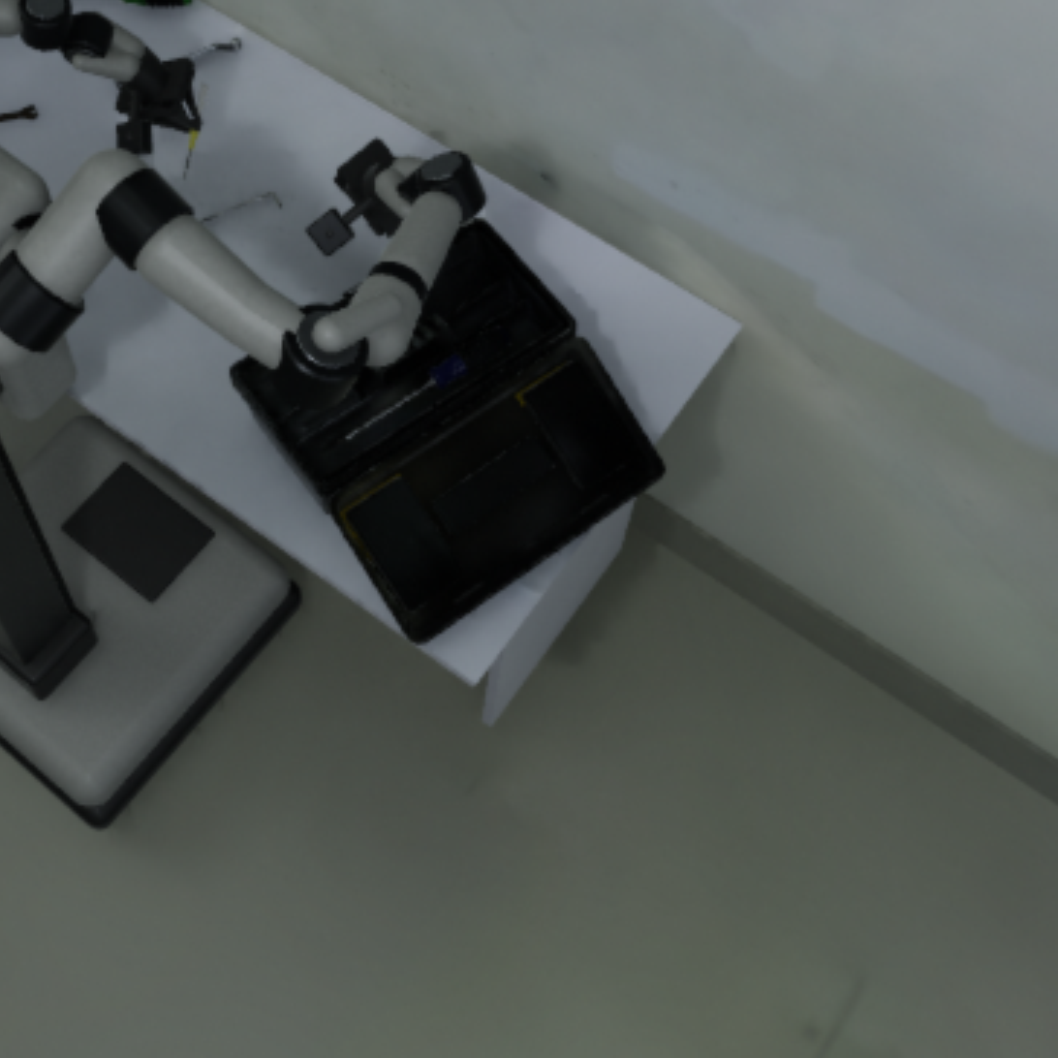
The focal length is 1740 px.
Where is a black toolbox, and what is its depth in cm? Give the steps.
Location: (501, 446)
Edge pixels: (323, 508), (574, 332)
Size in pixels = sqrt((574 - 323)**2 + (508 - 332)**2) = 307 px
True size ~ 38.4 cm
Depth = focal length * true size / size in pixels = 1740 * 38.4 / 307 = 217.6 cm
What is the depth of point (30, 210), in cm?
175.6
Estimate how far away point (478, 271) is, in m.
2.24
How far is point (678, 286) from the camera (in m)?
2.31
